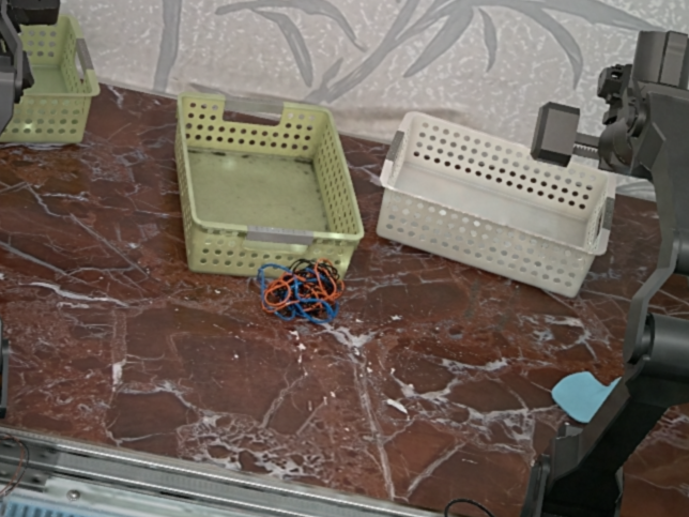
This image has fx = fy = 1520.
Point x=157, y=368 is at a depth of 1.67 meters.
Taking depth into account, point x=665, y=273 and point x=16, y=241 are 0.83 meters apart.
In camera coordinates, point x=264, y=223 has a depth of 1.92 meters.
